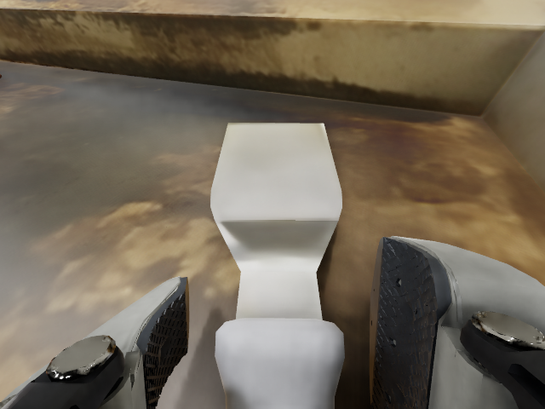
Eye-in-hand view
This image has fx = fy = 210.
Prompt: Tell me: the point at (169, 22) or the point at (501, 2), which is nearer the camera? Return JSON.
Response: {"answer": "point at (501, 2)"}

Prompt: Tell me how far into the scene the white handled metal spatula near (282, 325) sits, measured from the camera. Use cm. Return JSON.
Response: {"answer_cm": 5.6}

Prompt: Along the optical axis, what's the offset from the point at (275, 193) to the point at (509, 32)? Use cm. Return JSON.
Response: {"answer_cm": 5.2}

